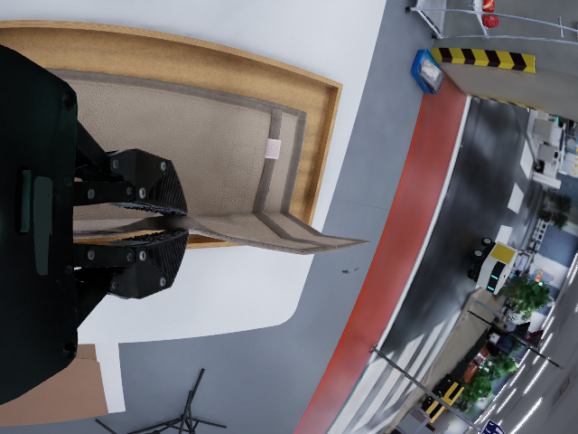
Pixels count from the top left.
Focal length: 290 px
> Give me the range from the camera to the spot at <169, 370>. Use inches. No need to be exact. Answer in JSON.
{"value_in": 56}
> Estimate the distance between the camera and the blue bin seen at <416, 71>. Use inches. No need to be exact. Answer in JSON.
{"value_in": 66}
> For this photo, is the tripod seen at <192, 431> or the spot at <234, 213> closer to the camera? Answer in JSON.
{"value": "spot at <234, 213>"}
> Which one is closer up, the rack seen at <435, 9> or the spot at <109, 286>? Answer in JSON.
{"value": "spot at <109, 286>"}
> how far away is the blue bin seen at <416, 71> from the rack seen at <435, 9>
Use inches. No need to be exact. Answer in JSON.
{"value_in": 18}
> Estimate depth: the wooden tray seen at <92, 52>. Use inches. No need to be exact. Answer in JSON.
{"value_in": 9}
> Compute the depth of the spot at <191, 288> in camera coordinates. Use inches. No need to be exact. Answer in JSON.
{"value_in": 17}
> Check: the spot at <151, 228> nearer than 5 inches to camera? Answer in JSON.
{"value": false}
